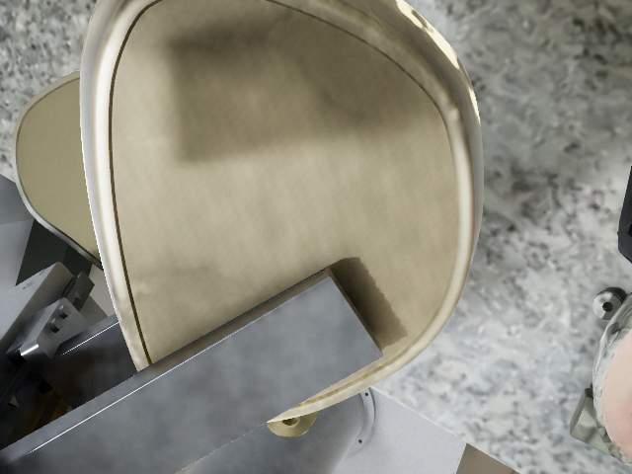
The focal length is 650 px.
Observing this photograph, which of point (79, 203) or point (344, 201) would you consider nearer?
point (344, 201)

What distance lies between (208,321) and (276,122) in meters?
0.047

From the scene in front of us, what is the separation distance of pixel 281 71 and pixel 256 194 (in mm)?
25

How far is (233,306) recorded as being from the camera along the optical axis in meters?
0.142

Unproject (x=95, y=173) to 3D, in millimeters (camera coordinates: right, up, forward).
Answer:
(-44, 13, 128)

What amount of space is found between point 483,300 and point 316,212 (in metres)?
0.184

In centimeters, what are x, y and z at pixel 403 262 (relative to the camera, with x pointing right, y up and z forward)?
(1.9, -0.5, 14.0)

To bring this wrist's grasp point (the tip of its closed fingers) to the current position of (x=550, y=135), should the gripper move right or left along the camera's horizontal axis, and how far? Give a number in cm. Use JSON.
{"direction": "right", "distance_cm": 10.3}

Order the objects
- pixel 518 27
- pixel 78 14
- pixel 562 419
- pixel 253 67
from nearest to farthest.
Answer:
pixel 253 67 → pixel 518 27 → pixel 562 419 → pixel 78 14

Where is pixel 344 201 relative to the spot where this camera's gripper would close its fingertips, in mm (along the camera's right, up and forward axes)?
(8, 1, 40)

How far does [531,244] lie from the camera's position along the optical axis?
287mm

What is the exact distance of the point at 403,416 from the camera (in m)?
1.113

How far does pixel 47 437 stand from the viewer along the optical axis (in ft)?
0.464

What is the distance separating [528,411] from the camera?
0.299m

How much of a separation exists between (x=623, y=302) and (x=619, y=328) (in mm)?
26

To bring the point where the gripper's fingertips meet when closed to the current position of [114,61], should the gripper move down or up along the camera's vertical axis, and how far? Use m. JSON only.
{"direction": "up", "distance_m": 0.026}

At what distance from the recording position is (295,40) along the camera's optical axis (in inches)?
4.72

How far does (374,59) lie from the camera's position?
0.400 ft

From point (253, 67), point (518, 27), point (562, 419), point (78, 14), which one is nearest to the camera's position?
point (253, 67)

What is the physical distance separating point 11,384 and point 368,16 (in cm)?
13.7

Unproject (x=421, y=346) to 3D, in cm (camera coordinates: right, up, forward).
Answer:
(2.4, -2.5, 14.8)

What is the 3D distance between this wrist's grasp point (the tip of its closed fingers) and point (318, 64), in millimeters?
39

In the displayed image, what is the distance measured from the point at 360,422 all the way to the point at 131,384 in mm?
1011

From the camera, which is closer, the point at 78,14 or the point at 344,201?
the point at 344,201

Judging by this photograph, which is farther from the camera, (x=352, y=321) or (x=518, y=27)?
(x=518, y=27)

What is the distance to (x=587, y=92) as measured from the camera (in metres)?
0.269

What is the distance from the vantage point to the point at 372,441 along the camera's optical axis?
114.0cm
